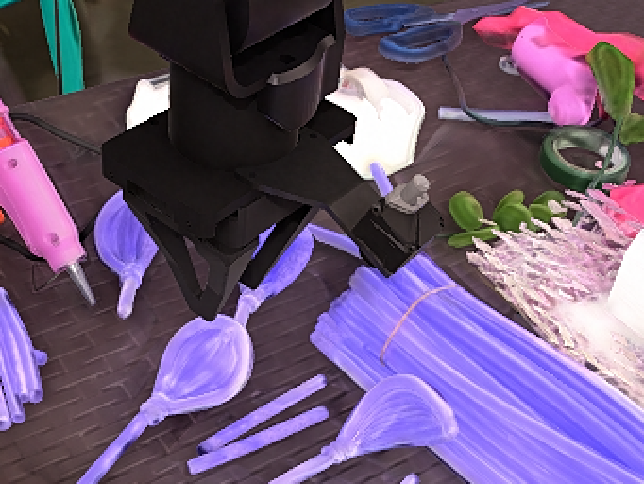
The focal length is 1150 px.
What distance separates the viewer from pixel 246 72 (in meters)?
0.453

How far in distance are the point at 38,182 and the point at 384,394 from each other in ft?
0.693

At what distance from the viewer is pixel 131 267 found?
2.034ft

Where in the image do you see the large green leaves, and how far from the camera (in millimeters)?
(610,72), 736 millimeters

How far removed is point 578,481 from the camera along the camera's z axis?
1.755 ft

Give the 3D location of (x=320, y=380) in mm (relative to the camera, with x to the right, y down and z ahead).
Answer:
(-1, 71, 589)

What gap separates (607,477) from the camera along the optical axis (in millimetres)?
525

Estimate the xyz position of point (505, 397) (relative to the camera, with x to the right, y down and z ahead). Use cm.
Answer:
(8.9, 7.6, 56.0)

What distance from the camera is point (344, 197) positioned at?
0.476 m

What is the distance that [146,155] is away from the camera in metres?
0.488

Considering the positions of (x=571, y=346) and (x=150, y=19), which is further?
(x=571, y=346)

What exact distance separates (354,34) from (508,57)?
11.6cm

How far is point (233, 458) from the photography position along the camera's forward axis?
55.1 centimetres

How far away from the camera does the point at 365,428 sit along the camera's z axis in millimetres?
550

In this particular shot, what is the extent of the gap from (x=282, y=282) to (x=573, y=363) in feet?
0.541

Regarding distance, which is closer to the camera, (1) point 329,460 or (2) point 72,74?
(1) point 329,460

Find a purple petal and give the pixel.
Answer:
(193, 360)

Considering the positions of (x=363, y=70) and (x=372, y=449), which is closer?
(x=372, y=449)

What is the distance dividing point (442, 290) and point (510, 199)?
0.114 metres
